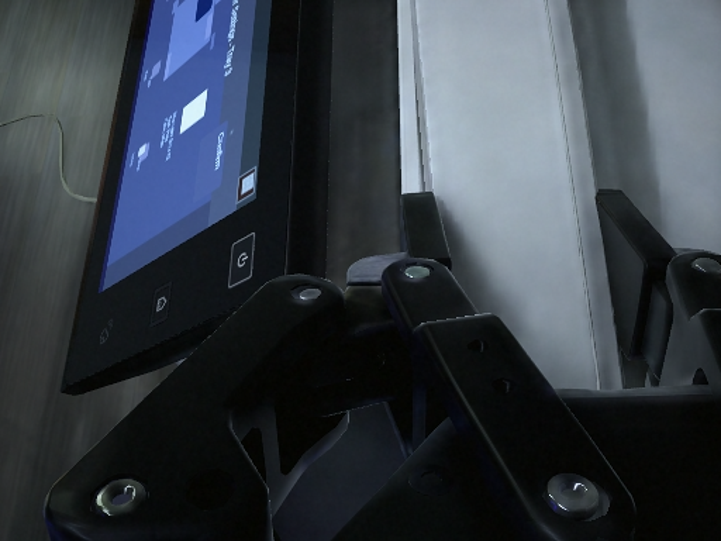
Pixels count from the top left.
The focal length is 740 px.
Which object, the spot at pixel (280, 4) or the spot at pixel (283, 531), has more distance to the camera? the spot at pixel (283, 531)
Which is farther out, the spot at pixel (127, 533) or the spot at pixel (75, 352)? the spot at pixel (75, 352)
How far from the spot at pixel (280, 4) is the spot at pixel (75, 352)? around 193 mm
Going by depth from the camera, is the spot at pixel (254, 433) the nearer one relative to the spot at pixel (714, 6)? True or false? true
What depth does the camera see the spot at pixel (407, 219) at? around 151 mm
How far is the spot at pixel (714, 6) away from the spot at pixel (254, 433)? around 205 mm
